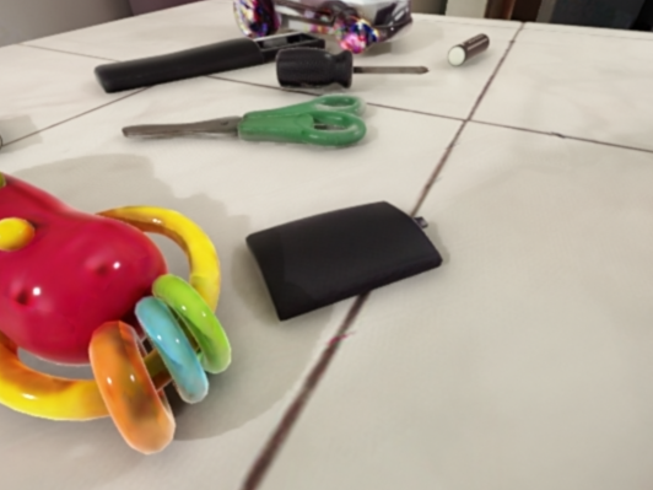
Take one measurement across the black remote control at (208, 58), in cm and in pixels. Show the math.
Actual span ≈ 17.2 cm
Edges: (97, 80), (320, 37)
Span in pixels = sqrt((320 - 97)^2 + (80 - 37)^2) = 227 px
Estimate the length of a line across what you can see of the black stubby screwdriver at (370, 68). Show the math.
Actual span ≈ 9.8 cm
Edges: (276, 68), (430, 68)
Span in pixels = 430 - 276 = 154 px
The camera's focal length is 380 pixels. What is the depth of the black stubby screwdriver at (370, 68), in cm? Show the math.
Depth = focal length * actual span / span in pixels = 380 * 9.8 / 154 = 24.2 cm
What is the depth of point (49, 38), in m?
0.365
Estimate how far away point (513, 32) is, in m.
0.367
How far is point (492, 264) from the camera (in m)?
0.126
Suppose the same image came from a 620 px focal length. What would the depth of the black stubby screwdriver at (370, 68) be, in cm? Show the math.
Depth = focal length * actual span / span in pixels = 620 * 9.8 / 154 = 39.5 cm
